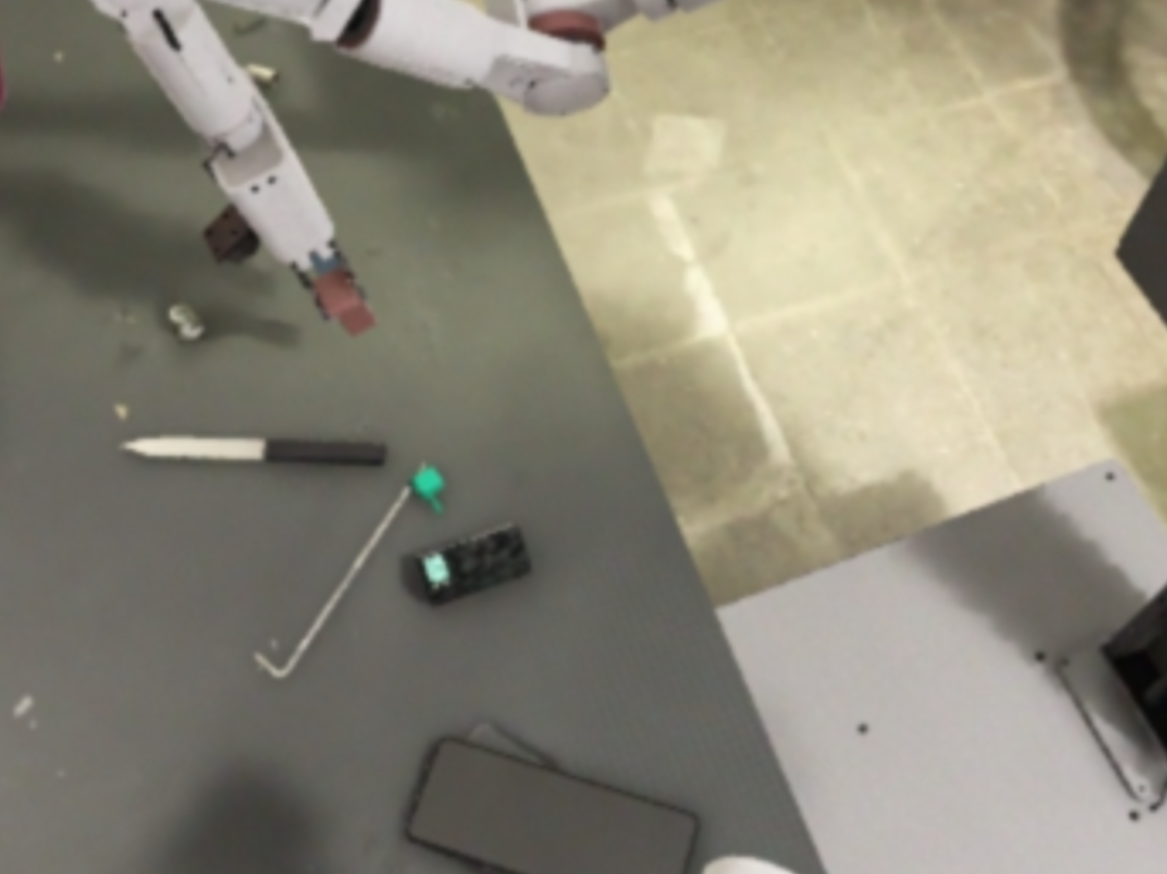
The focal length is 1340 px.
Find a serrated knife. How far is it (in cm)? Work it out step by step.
Pixel: (304, 447)
Endpoints: (129, 443), (387, 455)
Span in pixels = sqrt((387 - 129)**2 + (455 - 443)**2) = 258 px
Actual span ~ 19.4 cm
Distance from the camera = focal length * actual span / span in pixels = 1340 * 19.4 / 258 = 100.8 cm
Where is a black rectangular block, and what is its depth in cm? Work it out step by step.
Pixel: (474, 566)
Endpoints: (422, 583), (526, 547)
Span in pixels = sqrt((526 - 422)**2 + (583 - 547)**2) = 110 px
Actual span ~ 7.6 cm
Distance from the camera = focal length * actual span / span in pixels = 1340 * 7.6 / 110 = 92.6 cm
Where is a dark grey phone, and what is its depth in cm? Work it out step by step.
Pixel: (648, 862)
Endpoints: (422, 785), (686, 873)
Span in pixels = sqrt((686 - 422)**2 + (873 - 785)**2) = 278 px
Actual span ~ 17.8 cm
Distance from the camera = focal length * actual span / span in pixels = 1340 * 17.8 / 278 = 85.8 cm
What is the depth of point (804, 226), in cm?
225.4
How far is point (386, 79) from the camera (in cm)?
117.6
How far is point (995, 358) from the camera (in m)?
2.128
